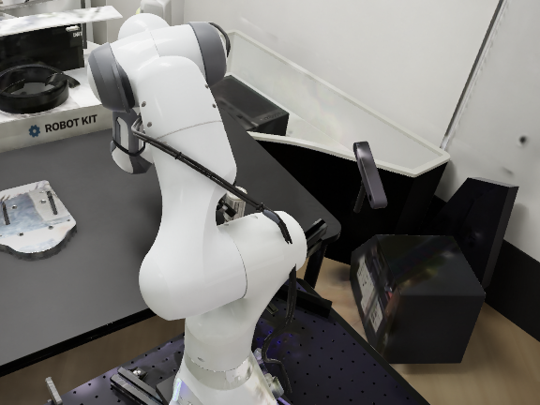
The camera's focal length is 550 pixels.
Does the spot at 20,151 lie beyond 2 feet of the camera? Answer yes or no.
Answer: Yes.
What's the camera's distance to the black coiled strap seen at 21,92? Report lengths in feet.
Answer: I'd say 5.2 feet.
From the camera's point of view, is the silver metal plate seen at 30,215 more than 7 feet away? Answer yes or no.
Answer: No.
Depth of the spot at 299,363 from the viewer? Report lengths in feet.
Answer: The camera is 3.7 feet from the spot at 299,363.
